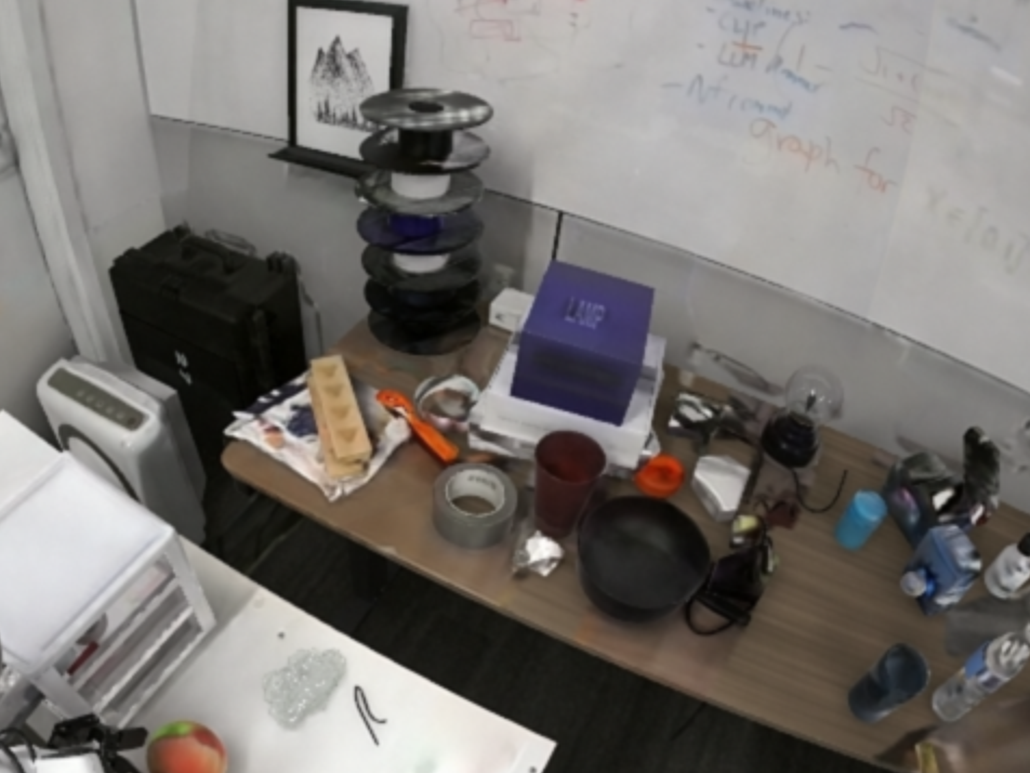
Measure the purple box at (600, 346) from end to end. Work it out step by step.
Real size: about 14.9 cm
Edges: (524, 325), (643, 359)
Size in pixels = sqrt((643 - 524)^2 + (359 - 325)^2) = 124 px
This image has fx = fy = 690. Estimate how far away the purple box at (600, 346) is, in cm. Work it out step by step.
Depth = focal length * real size / size in pixels = 690 * 14.9 / 124 = 82.9 cm
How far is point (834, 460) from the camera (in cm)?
102.1
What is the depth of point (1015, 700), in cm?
68.1
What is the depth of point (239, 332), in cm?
148.5
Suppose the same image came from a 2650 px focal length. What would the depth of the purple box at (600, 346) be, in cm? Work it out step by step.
Depth = focal length * real size / size in pixels = 2650 * 14.9 / 124 = 318.4 cm
